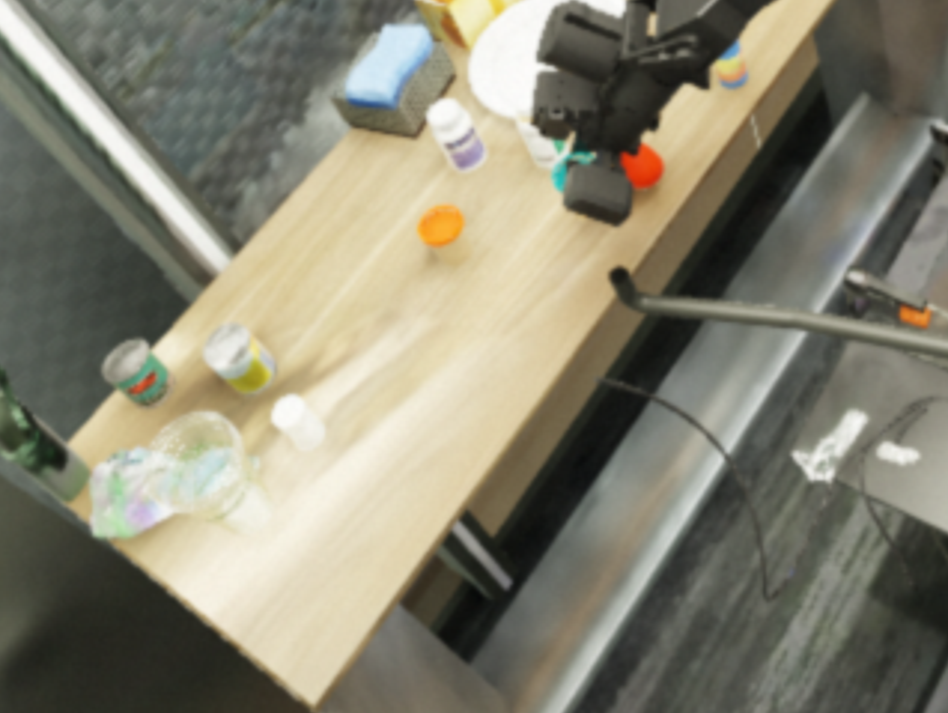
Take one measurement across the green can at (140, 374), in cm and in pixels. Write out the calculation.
Actual span ~ 7.6 cm
Edges: (114, 349), (165, 399)
Apparent span = sqrt((165 - 114)**2 + (399 - 349)**2) = 71 px
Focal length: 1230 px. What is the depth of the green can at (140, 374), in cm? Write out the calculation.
Distance = focal length * actual span / apparent span = 1230 * 7.6 / 71 = 131.7 cm
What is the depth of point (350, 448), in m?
1.23
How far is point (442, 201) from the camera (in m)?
1.40
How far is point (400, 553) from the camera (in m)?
1.14
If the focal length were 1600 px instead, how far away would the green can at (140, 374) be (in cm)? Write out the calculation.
Distance = focal length * actual span / apparent span = 1600 * 7.6 / 71 = 171.3 cm
